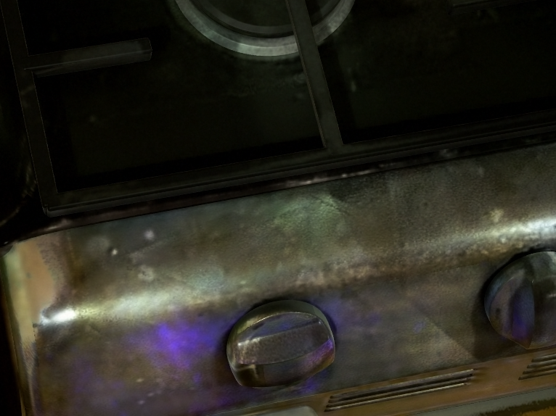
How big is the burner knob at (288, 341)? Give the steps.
Physical size ≈ 5.0 cm
Opposite edges: (228, 361), (330, 328)
Apparent size = sqrt((330 - 228)^2 + (361 - 328)^2) = 107 px
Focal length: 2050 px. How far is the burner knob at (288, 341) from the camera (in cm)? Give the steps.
Distance = focal length * physical size / apparent size = 2050 * 5.0 / 107 = 95.8 cm
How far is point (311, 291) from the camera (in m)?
0.954
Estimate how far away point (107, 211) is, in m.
0.961
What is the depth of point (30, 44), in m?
1.029
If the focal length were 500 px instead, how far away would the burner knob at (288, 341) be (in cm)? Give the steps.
Distance = focal length * physical size / apparent size = 500 * 5.0 / 107 = 23.4 cm
